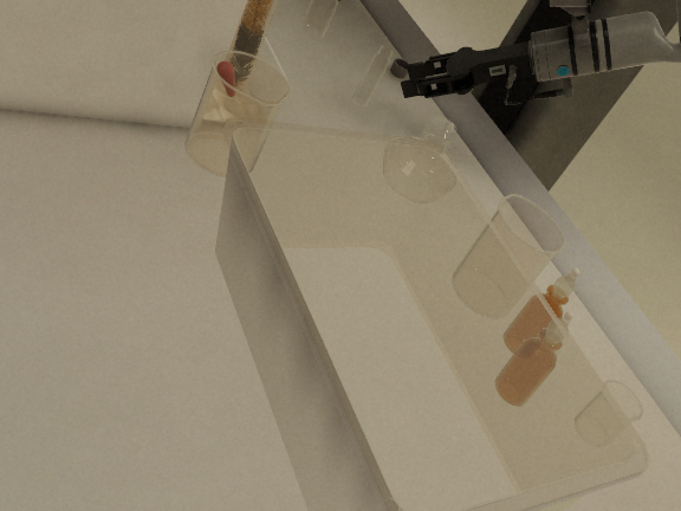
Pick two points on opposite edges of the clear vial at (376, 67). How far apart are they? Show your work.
True size ≈ 7.8 cm
Endpoints: (358, 104), (388, 47)
Apparent size = √((388 − 358)² + (104 − 47)²) = 64 px
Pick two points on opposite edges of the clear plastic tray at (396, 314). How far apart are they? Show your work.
True size ≈ 23.9 cm
Endpoints: (255, 365), (526, 268)
Apparent size = √((526 − 255)² + (365 − 268)²) = 288 px
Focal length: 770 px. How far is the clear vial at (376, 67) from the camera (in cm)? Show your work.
Distance = focal length × true size ÷ apparent size = 770 × 7.8 ÷ 64 = 93.8 cm
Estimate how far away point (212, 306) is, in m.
0.60
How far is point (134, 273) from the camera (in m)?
0.59
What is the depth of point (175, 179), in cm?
69.1
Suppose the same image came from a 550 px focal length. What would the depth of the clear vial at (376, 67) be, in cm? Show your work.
Distance = focal length × true size ÷ apparent size = 550 × 7.8 ÷ 64 = 67.0 cm
